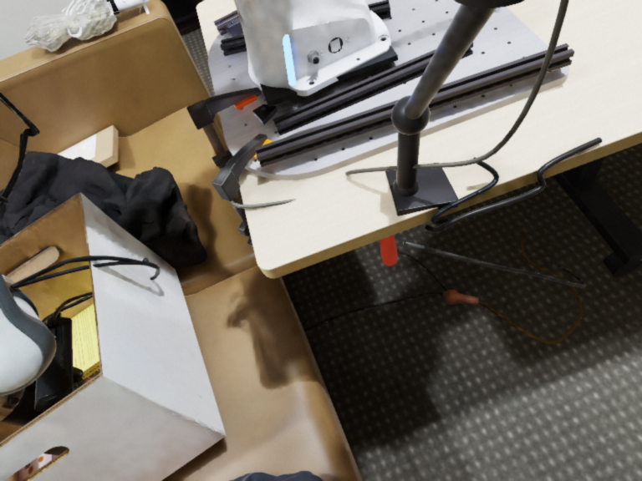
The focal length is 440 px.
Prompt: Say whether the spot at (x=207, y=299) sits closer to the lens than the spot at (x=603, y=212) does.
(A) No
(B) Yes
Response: B

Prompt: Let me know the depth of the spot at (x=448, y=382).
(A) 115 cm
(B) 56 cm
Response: A

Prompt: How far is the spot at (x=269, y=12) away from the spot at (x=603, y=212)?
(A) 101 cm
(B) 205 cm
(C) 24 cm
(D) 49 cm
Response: A

